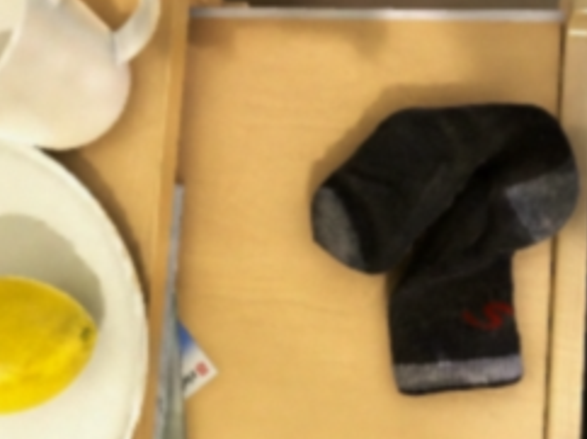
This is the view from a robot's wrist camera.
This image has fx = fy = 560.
> Distance of the white mug at column 10, row 61 from the lens? (Unit: millimeters)
254 mm
> Guess how far the black socks at column 469, row 260 is from the lens. (Unit: millimeters)
288 mm
> Tell me the distance between the camera and the yellow lemon at column 42, row 335. (Unit: millimeters)
285 mm
